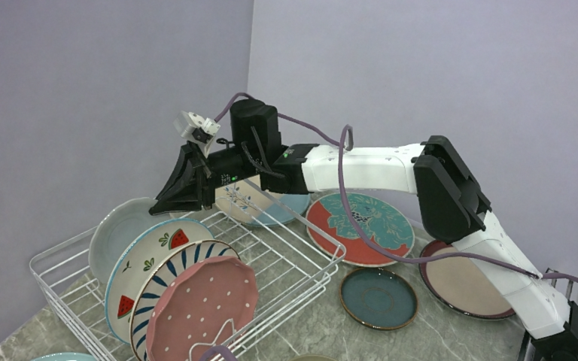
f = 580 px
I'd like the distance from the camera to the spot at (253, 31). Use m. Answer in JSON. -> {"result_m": 1.214}
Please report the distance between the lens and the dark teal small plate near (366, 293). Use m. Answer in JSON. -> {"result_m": 1.044}
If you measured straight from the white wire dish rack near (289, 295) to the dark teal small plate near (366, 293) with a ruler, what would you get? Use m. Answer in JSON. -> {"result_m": 0.216}
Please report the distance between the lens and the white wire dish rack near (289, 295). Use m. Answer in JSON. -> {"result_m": 0.880}
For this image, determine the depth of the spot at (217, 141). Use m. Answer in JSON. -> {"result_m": 0.936}
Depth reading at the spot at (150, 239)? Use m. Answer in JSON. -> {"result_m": 0.836}
